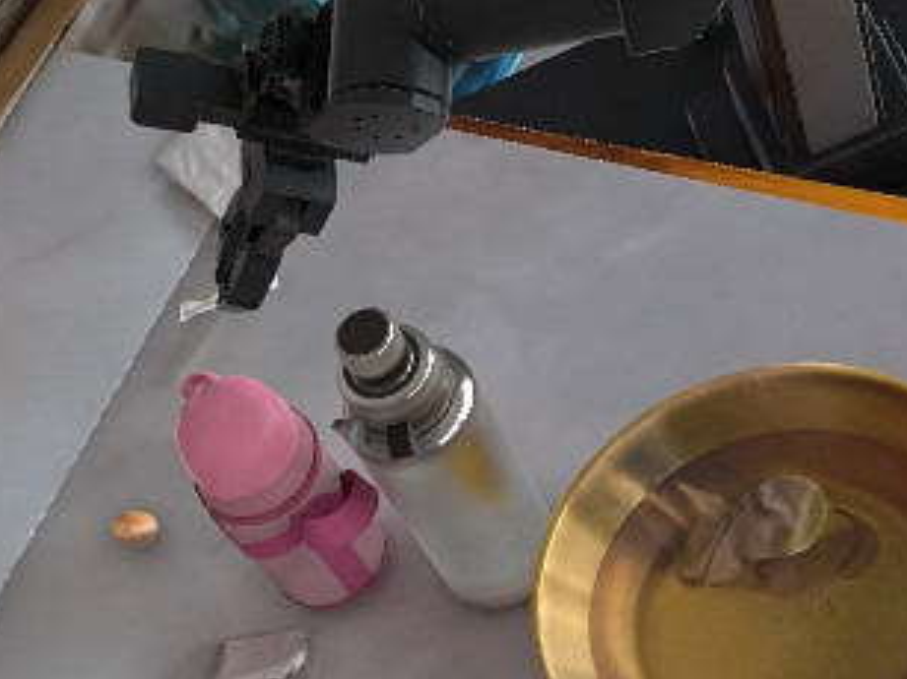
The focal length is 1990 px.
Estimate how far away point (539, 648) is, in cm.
125.9
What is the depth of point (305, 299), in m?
1.55
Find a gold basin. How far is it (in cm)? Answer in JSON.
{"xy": [754, 624], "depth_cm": 125.6}
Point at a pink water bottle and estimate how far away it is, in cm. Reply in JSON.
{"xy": [326, 518], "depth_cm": 129.0}
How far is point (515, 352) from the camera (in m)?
1.47
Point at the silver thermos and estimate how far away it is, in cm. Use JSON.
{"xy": [450, 482], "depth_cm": 123.6}
